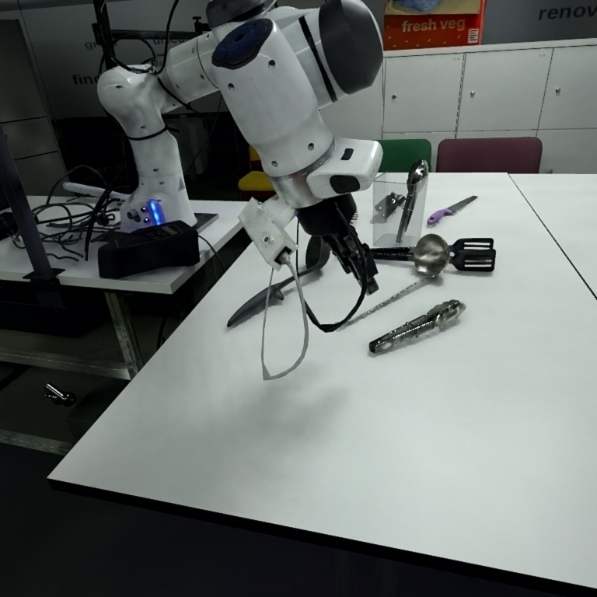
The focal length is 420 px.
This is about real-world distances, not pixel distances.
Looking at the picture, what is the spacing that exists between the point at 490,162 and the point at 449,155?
20.2cm

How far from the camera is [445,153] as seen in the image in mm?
2060

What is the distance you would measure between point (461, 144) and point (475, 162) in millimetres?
116

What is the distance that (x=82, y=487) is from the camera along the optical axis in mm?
500

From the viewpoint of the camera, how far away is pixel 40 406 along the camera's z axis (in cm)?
158.2

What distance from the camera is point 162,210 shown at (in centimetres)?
109.0

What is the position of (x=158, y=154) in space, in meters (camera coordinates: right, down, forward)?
(-0.341, -0.352, 1.037)

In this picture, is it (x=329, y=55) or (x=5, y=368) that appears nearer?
(x=329, y=55)

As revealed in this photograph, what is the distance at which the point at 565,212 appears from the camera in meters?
1.192

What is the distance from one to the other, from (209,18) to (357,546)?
34.10 inches

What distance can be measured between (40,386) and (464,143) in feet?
7.070

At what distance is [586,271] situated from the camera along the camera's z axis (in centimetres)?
88.4

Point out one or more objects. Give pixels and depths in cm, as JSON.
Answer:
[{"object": "black box", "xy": [178, 237], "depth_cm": 93.5}, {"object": "metal ladle", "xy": [431, 251], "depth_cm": 92.3}]

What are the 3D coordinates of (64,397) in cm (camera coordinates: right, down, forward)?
(-76.5, 32.5, 138.9)

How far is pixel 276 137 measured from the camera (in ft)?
1.417

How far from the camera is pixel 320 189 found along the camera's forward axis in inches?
18.52

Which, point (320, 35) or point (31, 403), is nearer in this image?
point (320, 35)

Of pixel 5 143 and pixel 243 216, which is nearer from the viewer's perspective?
pixel 243 216
